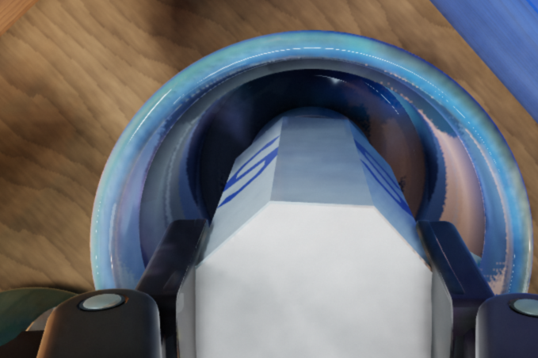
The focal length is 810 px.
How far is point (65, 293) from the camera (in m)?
0.208
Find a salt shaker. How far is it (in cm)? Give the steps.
Position in the image: (356, 334)
Opposite edges: (195, 270), (431, 273)
Apparent span = √((431 − 195)² + (273 − 270)²) = 236 px
Actual span ≈ 3.2 cm
Depth = focal length × actual span / apparent span = 810 × 3.2 / 236 = 11.0 cm
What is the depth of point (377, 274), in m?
0.111
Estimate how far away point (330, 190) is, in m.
0.117
